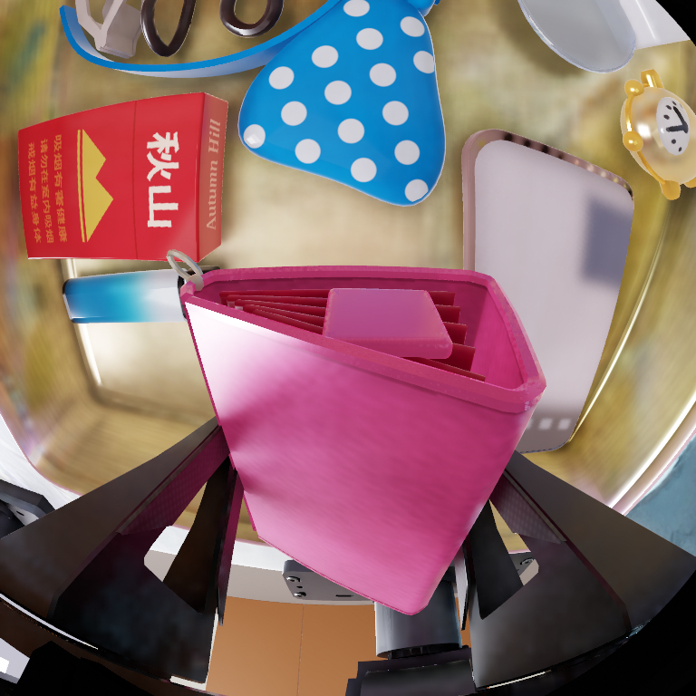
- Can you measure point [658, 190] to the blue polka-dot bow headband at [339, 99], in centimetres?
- 14.6cm
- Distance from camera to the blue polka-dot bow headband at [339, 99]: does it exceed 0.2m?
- No
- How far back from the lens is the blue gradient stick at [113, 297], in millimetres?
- Approximately 121mm.
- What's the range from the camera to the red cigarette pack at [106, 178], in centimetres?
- Around 8.7cm.
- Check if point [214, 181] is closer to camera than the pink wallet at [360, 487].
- No
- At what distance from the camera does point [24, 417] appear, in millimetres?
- That's 109mm.
